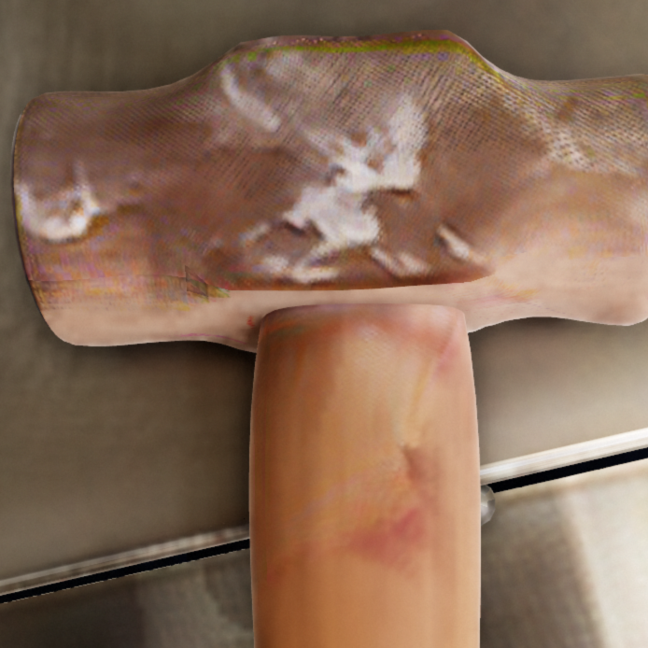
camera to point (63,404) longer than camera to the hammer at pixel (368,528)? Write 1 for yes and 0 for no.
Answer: 1
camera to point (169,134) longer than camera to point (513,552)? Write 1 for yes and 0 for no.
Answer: 0
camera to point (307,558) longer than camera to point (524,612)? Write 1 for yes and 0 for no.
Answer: 0
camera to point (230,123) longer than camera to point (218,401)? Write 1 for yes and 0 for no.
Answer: 0
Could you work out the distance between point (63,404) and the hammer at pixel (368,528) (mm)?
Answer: 55 mm
